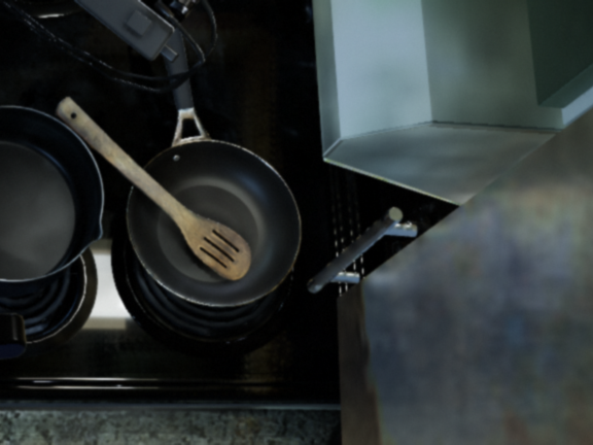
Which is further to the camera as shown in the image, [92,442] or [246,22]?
[246,22]

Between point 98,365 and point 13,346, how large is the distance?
0.460 metres

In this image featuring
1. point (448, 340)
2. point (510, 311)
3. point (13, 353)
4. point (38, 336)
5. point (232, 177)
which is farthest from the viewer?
point (232, 177)

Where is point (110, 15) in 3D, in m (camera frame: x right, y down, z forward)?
(-0.189, -0.210, 1.480)

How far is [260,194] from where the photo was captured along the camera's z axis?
1793 mm

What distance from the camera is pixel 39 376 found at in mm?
1670

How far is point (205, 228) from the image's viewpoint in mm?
1746

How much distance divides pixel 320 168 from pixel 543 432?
3.359ft

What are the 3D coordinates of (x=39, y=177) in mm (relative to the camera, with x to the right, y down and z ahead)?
(-303, -53, 1720)

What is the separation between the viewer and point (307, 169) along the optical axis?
185.6 centimetres

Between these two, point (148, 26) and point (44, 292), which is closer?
point (148, 26)

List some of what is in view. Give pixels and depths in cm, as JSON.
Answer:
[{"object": "wooden utensil", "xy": [194, 231], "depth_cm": 173.9}, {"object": "stove burner coil", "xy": [218, 327], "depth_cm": 174.3}]

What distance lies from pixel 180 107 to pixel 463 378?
85.5cm

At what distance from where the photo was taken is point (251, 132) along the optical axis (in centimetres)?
184.6

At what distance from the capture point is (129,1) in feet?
4.857

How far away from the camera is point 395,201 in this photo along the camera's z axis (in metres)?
1.684

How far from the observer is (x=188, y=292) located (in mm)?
1717

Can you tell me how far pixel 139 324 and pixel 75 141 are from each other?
231 mm
